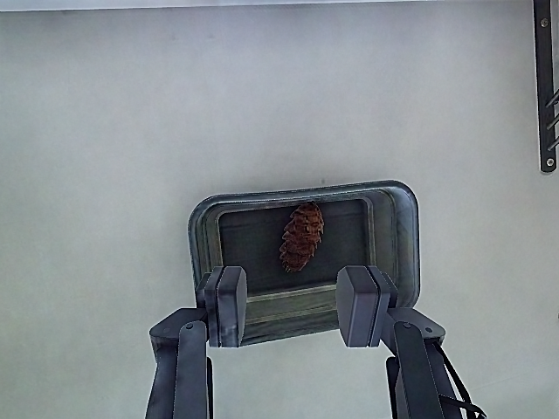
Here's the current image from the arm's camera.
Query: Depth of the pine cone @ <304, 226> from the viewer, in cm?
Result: 20.5 cm
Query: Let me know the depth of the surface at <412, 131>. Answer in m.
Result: 0.253 m
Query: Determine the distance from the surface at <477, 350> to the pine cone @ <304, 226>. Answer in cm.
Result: 26.9 cm
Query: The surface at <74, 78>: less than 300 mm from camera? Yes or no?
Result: Yes
